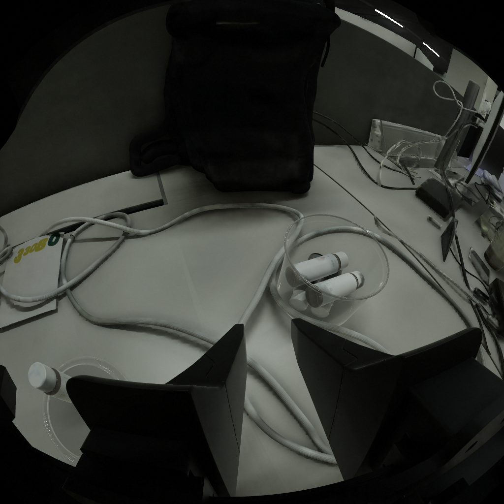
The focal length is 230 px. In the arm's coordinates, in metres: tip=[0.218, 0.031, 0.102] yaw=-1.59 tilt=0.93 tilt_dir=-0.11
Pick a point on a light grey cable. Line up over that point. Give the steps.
Light grey cable: at (14, 297)
Going straight down, the gripper lands at: (248, 382)
Error right in the picture ≈ -0.300 m
Error up in the picture ≈ 0.063 m
Picture right, in the arm's axes = (cos(yaw), sin(yaw)) = (cos(-1.59), sin(-1.59)) = (-0.019, -1.000)
Picture up, in the arm's axes = (-sin(yaw), cos(yaw)) = (1.000, -0.019)
Move = error right × picture right + error up × picture up = -0.300 × (-0.019, -1.000) + 0.063 × (1.000, -0.019) = (0.069, 0.299) m
Target = tip + move = (0.218, 0.031) + (0.069, 0.299) = (0.287, 0.330) m
Distance to move = √(0.069² + 0.299²) = 0.307 m
Lined up before the move (within 0.02 m)? 0.307 ≥ 0.02, so no
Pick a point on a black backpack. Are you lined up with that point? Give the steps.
Black backpack: at (263, 74)
Going straight down, the gripper lands at: (248, 382)
Error right in the picture ≈ 0.028 m
Error up in the picture ≈ 0.319 m
Picture right, in the arm's axes = (cos(yaw), sin(yaw)) = (cos(-1.59), sin(-1.59)) = (-0.019, -1.000)
Picture up, in the arm's axes = (-sin(yaw), cos(yaw)) = (1.000, -0.019)
Move = error right × picture right + error up × picture up = 0.028 × (-0.019, -1.000) + 0.319 × (1.000, -0.019) = (0.318, -0.034) m
Target = tip + move = (0.218, 0.031) + (0.318, -0.034) = (0.536, -0.003) m
Distance to move = √(0.318² + (-0.034)²) = 0.320 m
Lined up (within 0.02 m)? 0.320 ≥ 0.02, so no
